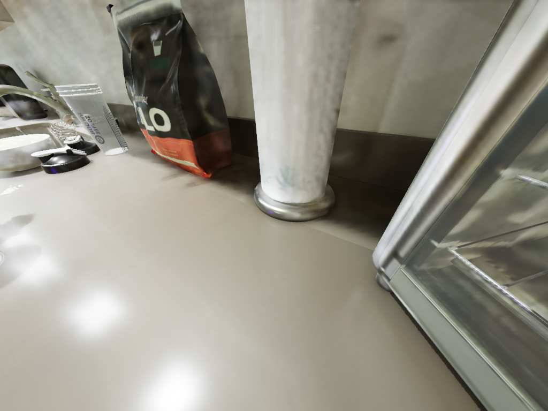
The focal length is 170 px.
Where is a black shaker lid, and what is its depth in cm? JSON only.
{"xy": [64, 159], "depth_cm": 47.2}
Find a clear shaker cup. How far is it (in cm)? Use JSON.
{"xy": [108, 141], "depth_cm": 53.8}
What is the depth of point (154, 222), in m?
0.304
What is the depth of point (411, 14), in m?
0.248
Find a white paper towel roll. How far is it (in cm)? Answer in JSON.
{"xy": [288, 106], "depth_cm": 20.7}
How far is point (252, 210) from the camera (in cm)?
32.5
